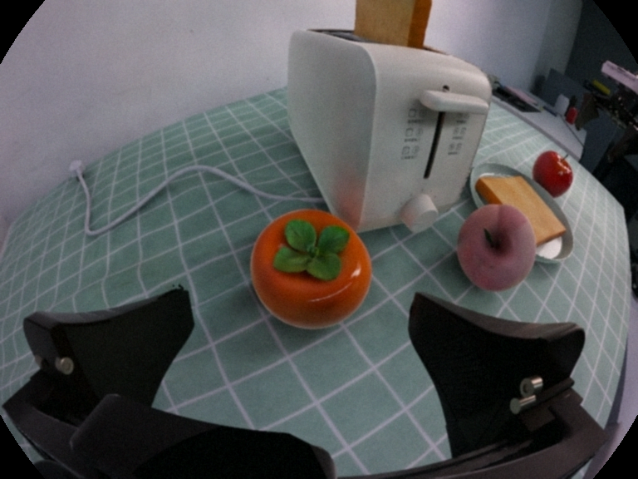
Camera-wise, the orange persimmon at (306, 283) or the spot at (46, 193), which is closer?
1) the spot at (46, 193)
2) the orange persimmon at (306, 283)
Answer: 2
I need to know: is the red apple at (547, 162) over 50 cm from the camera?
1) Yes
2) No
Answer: 2
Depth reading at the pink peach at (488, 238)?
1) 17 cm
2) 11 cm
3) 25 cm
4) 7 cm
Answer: 1
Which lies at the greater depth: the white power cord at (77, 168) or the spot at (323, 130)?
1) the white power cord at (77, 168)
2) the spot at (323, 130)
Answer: 1
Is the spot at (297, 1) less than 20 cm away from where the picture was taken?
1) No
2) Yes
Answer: 1
